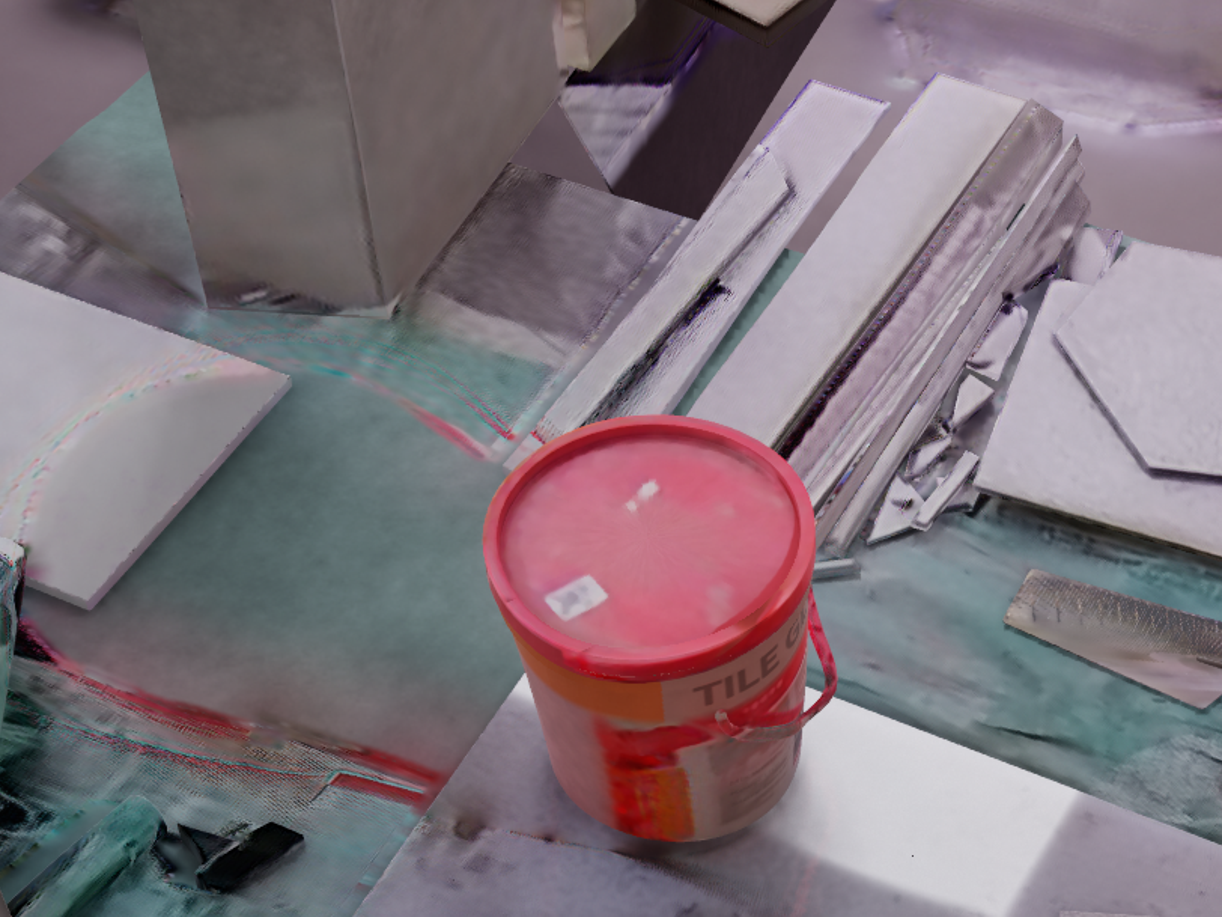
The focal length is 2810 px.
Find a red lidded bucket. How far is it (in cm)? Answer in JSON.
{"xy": [659, 759], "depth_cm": 203.6}
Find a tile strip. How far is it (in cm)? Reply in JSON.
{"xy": [811, 447], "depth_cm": 238.9}
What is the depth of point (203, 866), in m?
2.12
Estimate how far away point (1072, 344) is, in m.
2.44
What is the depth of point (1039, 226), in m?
2.59
